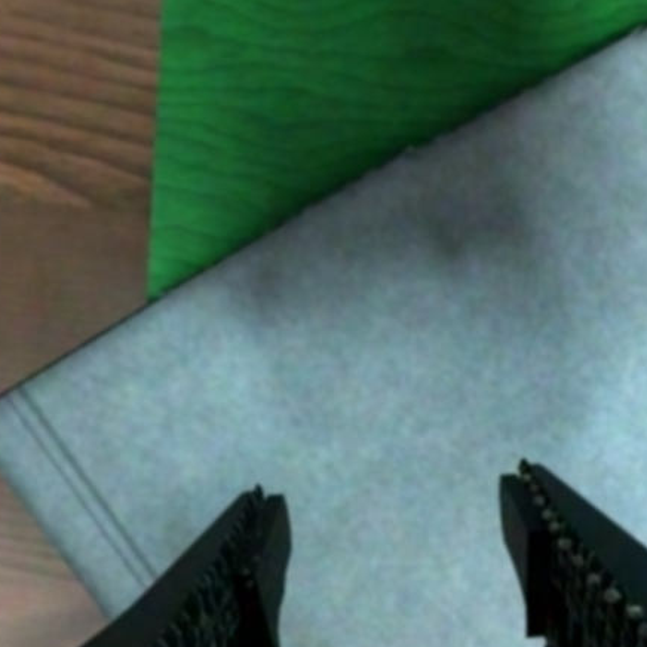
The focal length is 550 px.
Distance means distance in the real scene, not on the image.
distance between the spot at <69, 342> and the spot at <125, 558> - 14 cm
the spot at <345, 640> z distance from camera - 16 cm
distance the spot at <313, 469> to the spot at <238, 119> - 10 cm
distance the spot at <334, 263> to the spot at <345, 640> - 11 cm
